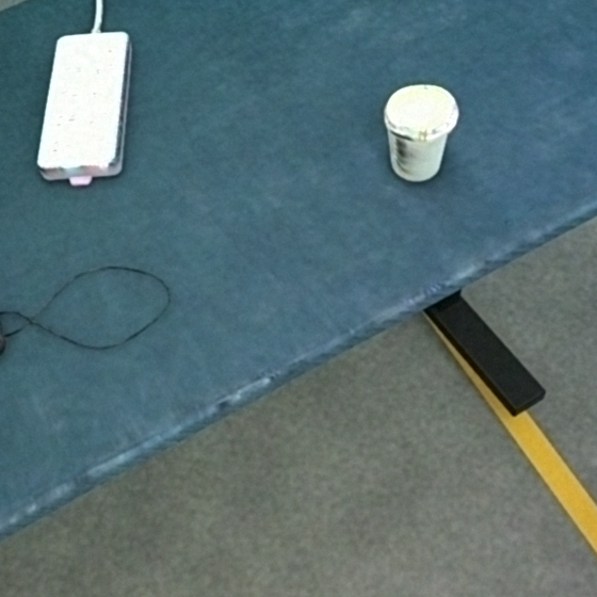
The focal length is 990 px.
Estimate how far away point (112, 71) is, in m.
1.263
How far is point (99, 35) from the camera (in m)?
1.306
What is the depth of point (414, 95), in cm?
110.1
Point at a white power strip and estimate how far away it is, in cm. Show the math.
Position in the image: (97, 129)
Edge pixels: (48, 101), (125, 113)
Apparent size = √((125 - 48)² + (113 - 101)²) = 78 px
True size ≈ 10.3 cm
Depth = focal length × true size / apparent size = 990 × 10.3 / 78 = 130.7 cm
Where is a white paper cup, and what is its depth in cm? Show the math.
Position in the image: (420, 167)
Edge pixels: (391, 154), (441, 158)
Apparent size = √((441 - 391)² + (158 - 154)²) = 50 px
True size ≈ 5.7 cm
Depth = focal length × true size / apparent size = 990 × 5.7 / 50 = 112.9 cm
